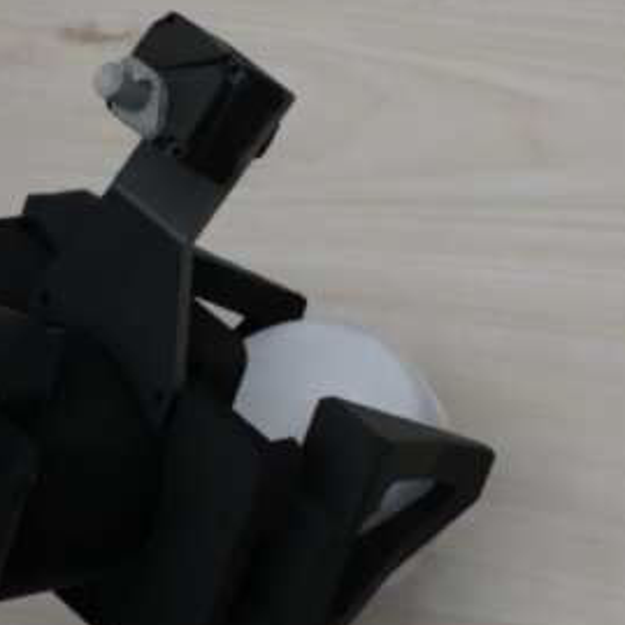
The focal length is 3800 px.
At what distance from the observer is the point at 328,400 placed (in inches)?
32.62

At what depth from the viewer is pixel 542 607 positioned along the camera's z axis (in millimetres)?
944

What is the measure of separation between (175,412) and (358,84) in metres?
0.24

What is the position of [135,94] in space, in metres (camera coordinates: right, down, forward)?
(-0.036, -0.045, 0.788)

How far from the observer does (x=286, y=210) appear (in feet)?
3.37

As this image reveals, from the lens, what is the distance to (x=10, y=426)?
78.6cm

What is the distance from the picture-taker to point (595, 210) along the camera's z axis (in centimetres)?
99.5

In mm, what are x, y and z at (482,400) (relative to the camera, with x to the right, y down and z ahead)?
(44, 23, 979)

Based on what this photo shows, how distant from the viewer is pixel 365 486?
0.82m

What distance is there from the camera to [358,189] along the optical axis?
3.359 feet

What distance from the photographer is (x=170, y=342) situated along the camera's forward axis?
813 mm

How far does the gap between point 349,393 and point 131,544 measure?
0.09 metres

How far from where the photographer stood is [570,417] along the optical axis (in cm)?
96.8

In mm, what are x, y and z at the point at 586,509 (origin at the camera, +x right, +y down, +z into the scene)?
(69, 50, 953)
